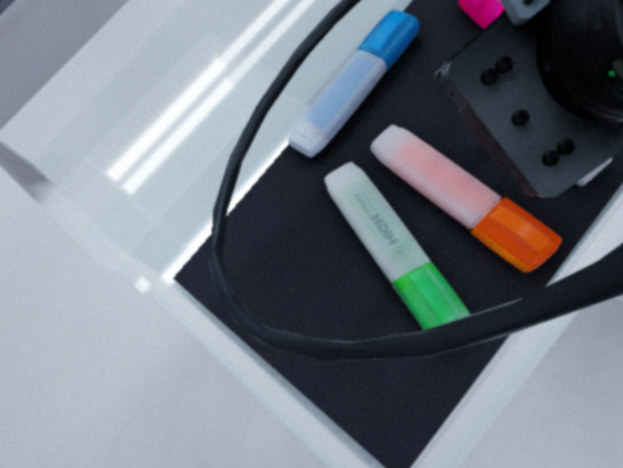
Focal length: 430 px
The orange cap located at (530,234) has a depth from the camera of 9 inches.
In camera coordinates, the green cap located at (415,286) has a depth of 9 inches.
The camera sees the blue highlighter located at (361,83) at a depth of 12 inches.
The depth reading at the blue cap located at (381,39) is 12 inches.
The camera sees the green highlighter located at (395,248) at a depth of 10 inches.
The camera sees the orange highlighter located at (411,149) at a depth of 11 inches.
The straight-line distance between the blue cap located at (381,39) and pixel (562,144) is 7 inches.
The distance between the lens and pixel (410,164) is 10 inches.
